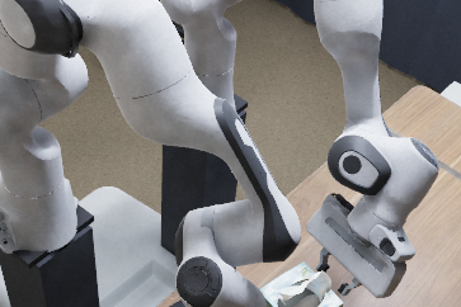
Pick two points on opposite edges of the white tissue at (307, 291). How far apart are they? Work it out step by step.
Real span ≈ 10.4 cm
Opposite edges: (278, 306), (331, 280)
Span in pixels = √((331 − 278)² + (306 − 280)²) = 59 px
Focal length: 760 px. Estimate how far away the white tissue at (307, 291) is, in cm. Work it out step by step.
Distance = focal length × real span ÷ span in pixels = 760 × 10.4 ÷ 59 = 134.0 cm
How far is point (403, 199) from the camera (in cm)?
126.7
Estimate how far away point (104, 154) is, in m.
2.90
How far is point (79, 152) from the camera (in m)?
2.89
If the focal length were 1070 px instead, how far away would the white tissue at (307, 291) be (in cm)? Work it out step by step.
Distance = focal length × real span ÷ span in pixels = 1070 × 10.4 ÷ 59 = 188.6 cm
